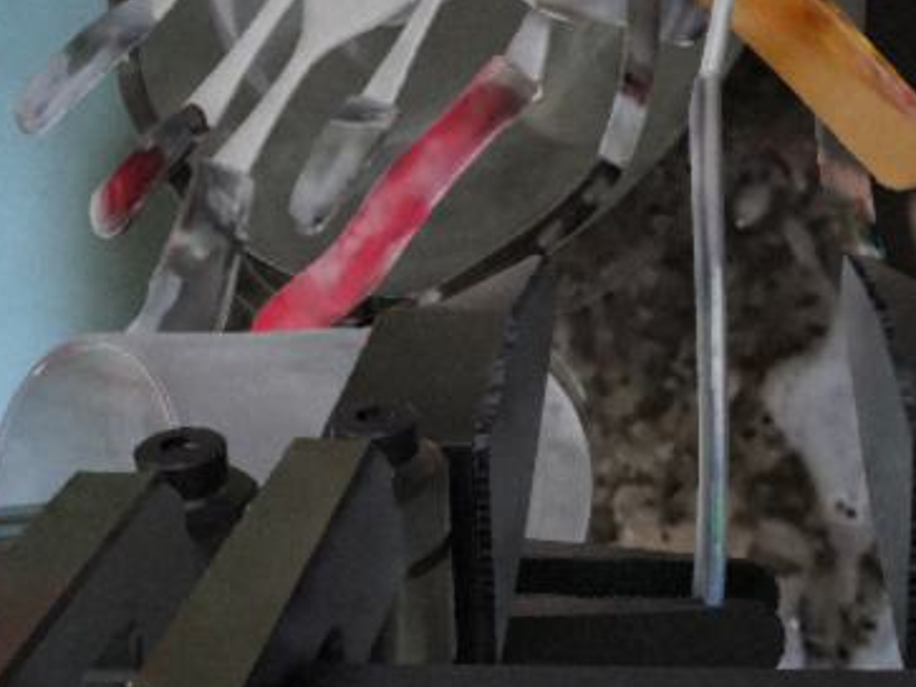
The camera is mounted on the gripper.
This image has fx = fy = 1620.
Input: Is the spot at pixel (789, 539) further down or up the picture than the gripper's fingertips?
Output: down
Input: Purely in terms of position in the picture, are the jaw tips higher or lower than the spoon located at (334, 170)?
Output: lower
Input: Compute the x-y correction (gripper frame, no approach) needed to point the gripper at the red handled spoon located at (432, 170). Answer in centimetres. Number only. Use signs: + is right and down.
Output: (-6.1, 4.6)
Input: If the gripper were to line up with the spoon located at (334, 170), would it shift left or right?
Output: left
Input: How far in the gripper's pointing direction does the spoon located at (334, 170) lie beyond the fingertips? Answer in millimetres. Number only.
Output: 210
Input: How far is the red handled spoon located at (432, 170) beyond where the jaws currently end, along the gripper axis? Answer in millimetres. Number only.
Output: 187
